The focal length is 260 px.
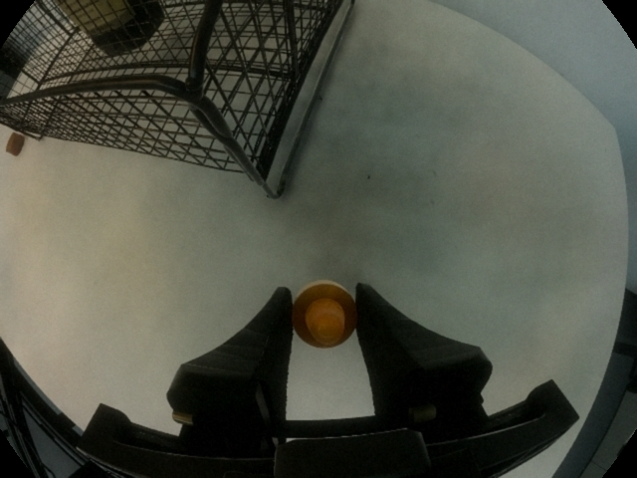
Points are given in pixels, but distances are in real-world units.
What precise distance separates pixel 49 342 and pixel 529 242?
48.3 cm

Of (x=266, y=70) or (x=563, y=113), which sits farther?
(x=563, y=113)

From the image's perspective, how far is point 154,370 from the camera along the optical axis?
15.2 cm

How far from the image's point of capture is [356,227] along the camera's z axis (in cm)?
16.1

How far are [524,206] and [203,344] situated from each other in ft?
0.883

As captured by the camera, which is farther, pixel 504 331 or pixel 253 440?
pixel 504 331

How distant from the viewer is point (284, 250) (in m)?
0.160

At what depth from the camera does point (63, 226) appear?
16.1cm

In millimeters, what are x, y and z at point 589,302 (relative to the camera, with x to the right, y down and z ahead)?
(290, 68, 155)

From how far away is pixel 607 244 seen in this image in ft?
0.527

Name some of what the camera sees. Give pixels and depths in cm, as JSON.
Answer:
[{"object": "black wire rack", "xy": [207, 112], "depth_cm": 5.3}]

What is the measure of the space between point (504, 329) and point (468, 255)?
0.071 meters

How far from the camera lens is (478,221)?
0.162m

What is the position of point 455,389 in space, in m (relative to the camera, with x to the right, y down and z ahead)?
(0.034, 0.038, 0.050)

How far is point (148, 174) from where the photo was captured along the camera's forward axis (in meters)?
0.164

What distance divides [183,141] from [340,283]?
0.155 meters

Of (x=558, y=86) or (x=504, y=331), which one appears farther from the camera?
(x=558, y=86)

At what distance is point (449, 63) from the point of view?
17.4 centimetres
